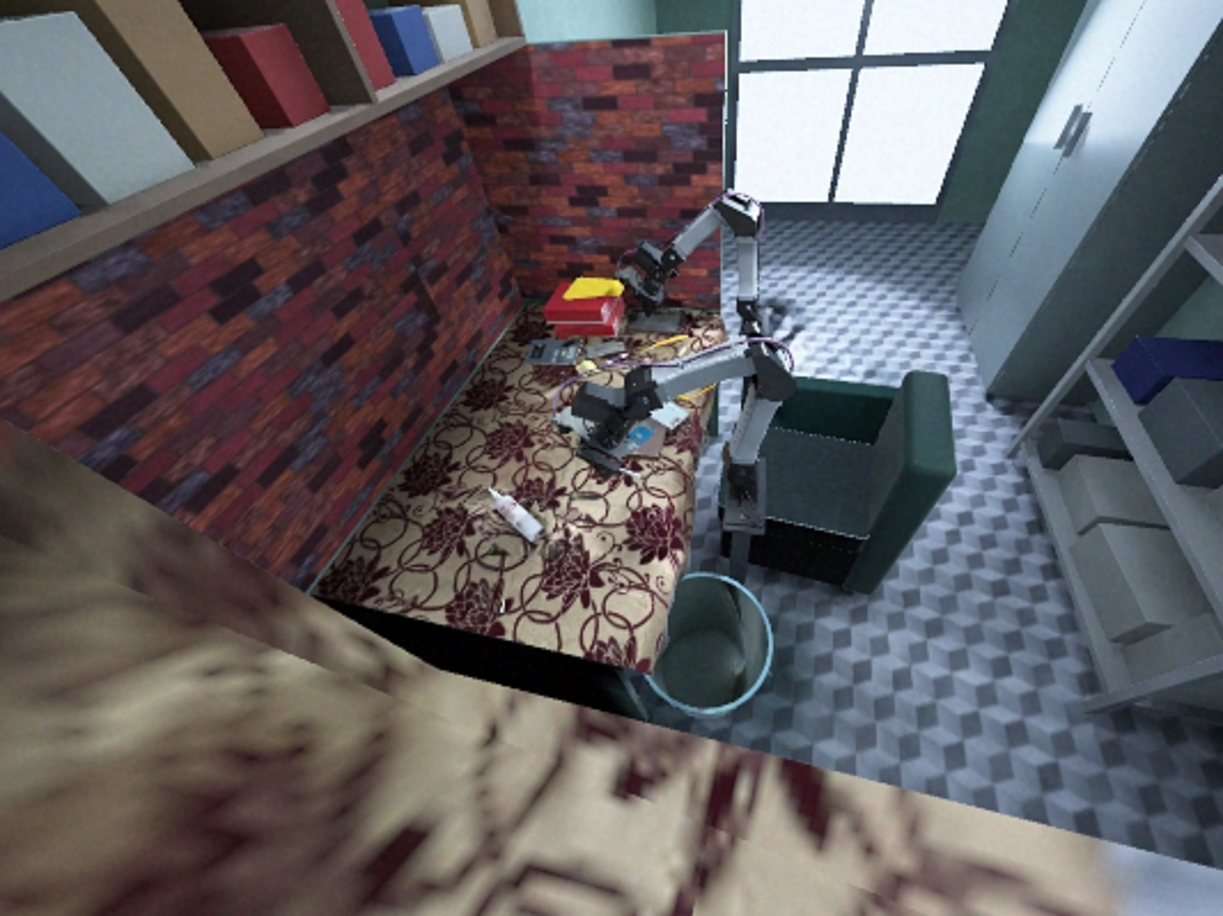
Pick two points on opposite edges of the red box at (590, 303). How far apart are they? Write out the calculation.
Real size ≈ 23.9 cm
Edge pixels: (548, 303), (616, 303)
Size in the image = 616 - 548 = 68 px
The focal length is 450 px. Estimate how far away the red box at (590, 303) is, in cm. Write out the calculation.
Distance from the camera = focal length · real size / size in the image = 450 · 23.9 / 68 = 158.2 cm
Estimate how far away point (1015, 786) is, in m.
1.243
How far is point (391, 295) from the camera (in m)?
1.174
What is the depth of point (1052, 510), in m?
1.648
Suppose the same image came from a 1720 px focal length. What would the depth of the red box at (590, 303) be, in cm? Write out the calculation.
Distance from the camera = focal length · real size / size in the image = 1720 · 23.9 / 68 = 604.5 cm
